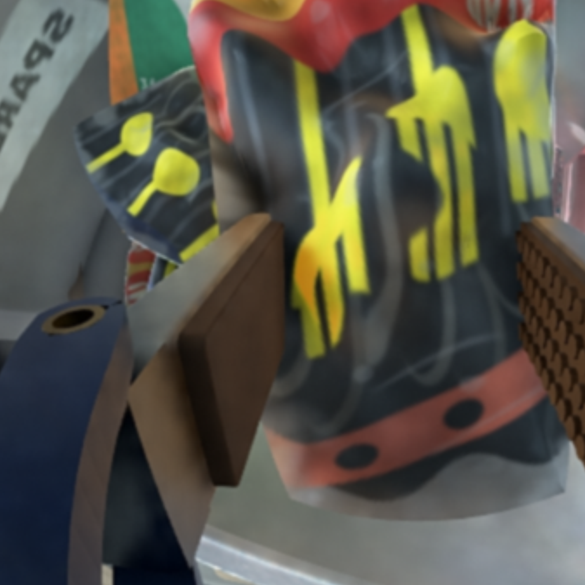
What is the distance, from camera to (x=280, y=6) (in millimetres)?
95

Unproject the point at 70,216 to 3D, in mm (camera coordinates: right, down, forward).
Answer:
(-133, -44, 282)

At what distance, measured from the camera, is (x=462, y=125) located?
7.5cm

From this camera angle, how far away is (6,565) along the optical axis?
0.017m

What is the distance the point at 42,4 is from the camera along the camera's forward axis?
0.665 feet

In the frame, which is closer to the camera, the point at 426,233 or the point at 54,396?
the point at 54,396

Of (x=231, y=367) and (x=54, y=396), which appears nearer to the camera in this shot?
(x=54, y=396)

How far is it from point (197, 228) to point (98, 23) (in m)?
0.154

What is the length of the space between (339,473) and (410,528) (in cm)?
6.7

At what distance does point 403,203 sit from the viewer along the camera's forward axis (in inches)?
2.89

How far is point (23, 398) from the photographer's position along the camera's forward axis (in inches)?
1.19

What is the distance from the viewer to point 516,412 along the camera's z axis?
0.079 m

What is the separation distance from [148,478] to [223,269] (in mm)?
31

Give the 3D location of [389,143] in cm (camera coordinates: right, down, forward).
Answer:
(1.4, -2.2, 7.0)

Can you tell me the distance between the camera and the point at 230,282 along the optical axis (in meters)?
0.063

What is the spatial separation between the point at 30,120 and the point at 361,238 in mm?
224
